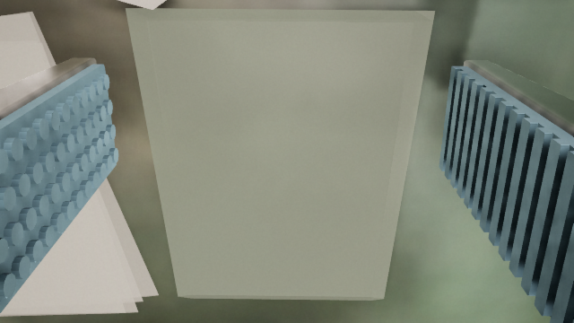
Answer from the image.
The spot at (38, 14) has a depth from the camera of 11 centimeters.
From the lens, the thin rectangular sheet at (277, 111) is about 12 centimeters away.
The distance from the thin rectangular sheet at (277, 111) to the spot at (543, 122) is 6 centimeters.
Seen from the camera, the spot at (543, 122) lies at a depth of 7 centimeters.
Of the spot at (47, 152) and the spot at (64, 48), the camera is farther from the spot at (64, 48).
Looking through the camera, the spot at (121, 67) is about 12 centimeters away.
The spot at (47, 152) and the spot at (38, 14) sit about 5 centimeters from each other.
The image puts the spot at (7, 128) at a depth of 7 centimeters.
